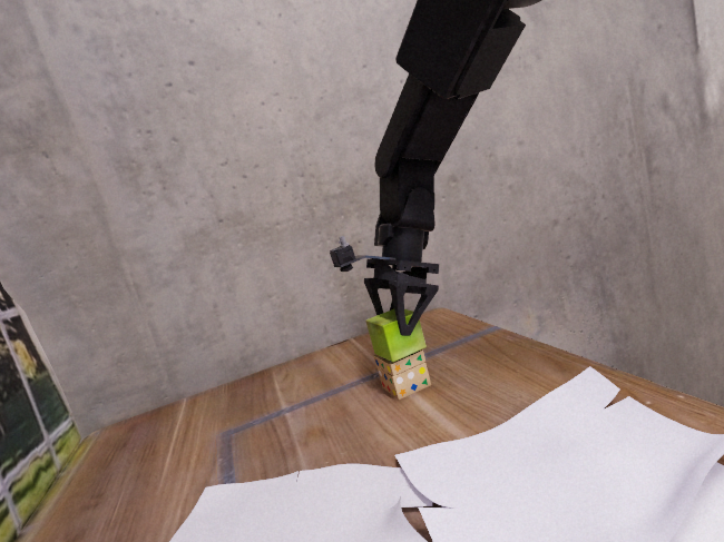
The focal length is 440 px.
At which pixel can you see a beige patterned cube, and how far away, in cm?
[410, 382], 61.3 cm

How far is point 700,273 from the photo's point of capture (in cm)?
121.7

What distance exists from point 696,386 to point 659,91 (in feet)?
2.655

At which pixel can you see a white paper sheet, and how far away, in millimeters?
[558, 491], 365 millimeters

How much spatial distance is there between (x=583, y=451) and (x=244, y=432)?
449mm

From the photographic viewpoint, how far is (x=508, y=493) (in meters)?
0.381

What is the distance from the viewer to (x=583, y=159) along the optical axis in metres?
1.077

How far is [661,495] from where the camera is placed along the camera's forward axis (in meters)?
0.341

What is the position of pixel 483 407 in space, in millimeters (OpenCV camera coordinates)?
(148, 169, 535)

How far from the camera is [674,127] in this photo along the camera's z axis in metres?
1.155

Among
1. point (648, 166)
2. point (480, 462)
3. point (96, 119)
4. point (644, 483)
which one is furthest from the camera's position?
point (648, 166)

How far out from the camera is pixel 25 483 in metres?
0.565

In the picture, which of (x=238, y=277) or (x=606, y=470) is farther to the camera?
(x=238, y=277)

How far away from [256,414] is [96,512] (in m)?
0.235

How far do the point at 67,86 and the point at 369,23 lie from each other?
1.873ft

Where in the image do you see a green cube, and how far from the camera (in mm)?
[388, 332], 589 mm

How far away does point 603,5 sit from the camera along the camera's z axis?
106.4 cm

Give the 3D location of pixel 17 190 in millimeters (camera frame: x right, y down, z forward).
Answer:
(-588, -135, 737)

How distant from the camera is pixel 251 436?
61.5cm

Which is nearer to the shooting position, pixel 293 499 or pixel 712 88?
pixel 293 499
